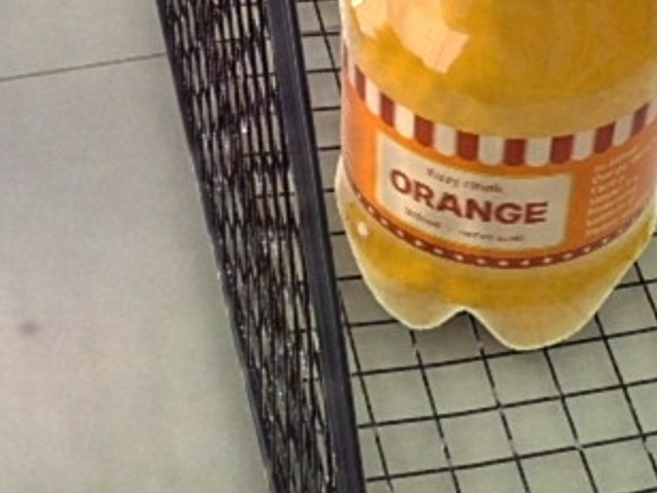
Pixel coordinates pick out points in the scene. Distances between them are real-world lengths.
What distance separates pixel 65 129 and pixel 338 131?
0.200 feet

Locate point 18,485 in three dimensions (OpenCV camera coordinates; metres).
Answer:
(-0.058, 0.045, 0.311)

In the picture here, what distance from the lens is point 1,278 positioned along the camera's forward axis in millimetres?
344

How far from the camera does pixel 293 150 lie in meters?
0.189

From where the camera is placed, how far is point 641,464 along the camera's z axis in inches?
12.21

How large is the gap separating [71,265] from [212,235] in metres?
0.030

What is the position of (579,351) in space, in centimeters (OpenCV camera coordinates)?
(5.1, 2.1, 32.9)

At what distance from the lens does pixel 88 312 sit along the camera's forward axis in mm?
338

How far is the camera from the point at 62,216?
0.356 meters

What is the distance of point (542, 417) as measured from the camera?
0.318 metres

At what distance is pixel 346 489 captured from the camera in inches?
7.69

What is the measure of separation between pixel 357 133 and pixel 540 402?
6.7 centimetres

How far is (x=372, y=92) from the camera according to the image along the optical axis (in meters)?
0.283
